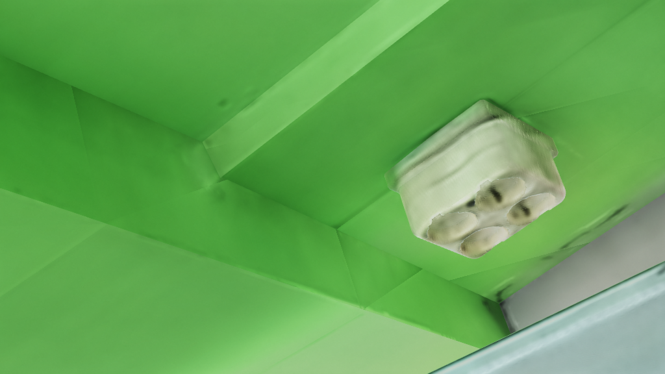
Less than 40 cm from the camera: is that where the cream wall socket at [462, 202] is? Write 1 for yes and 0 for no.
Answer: 0
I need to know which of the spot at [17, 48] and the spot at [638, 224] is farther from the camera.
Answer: The spot at [638, 224].
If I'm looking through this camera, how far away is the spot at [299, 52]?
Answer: 81.9 cm.
